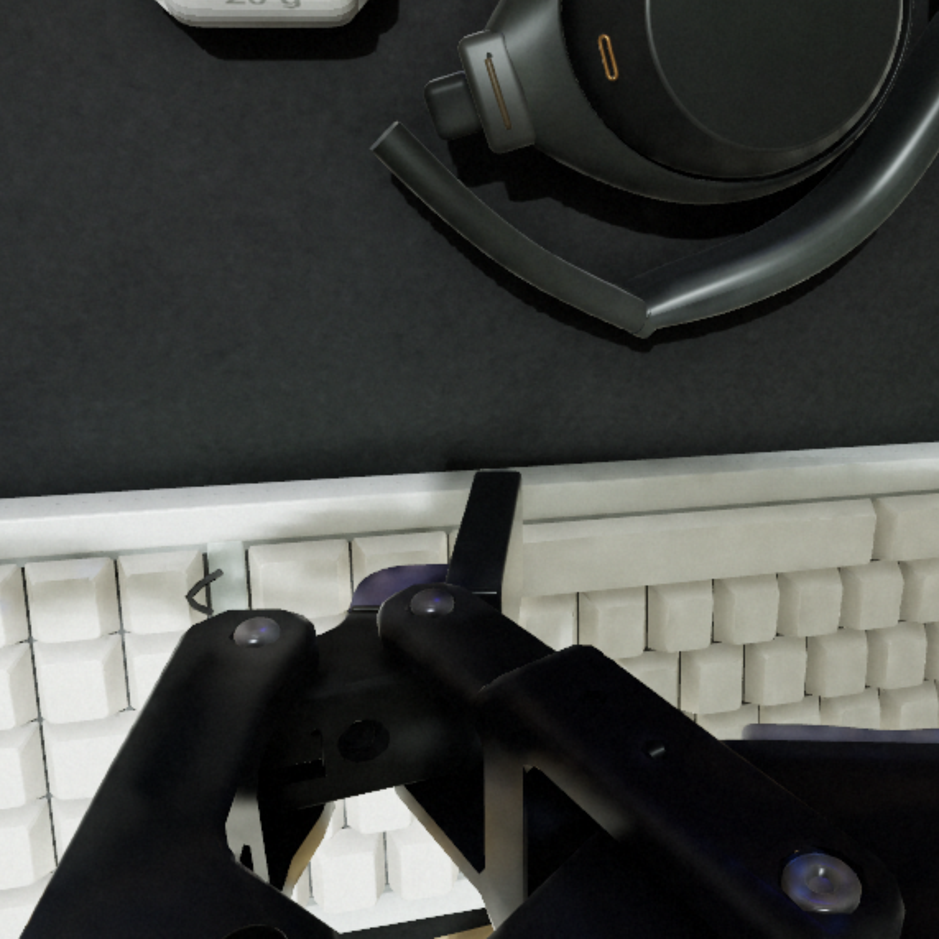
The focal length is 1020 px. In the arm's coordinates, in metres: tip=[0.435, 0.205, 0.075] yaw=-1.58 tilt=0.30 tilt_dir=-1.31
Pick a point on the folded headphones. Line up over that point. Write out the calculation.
Folded headphones: at (647, 120)
Where the gripper would land: (599, 359)
Error right in the image: about -0.004 m
Error up in the image: about 0.060 m
Image right, in the arm's axes = (cos(yaw), sin(yaw)) = (cos(-1.58), sin(-1.58)) = (-0.009, -1.000)
Image up, in the arm's axes = (-sin(yaw), cos(yaw)) = (1.000, -0.009)
Move = error right * image right + error up * image up = -0.004 * (-0.009, -1.000) + 0.060 * (1.000, -0.009) = (0.060, 0.003) m
New position = tip + move = (0.435, 0.205) + (0.060, 0.003) = (0.495, 0.208) m
Length of the move = sqrt(0.060^2 + 0.003^2) = 0.060 m
Lined up to begin with (within 0.02 m)? 0.060 >= 0.02, so no
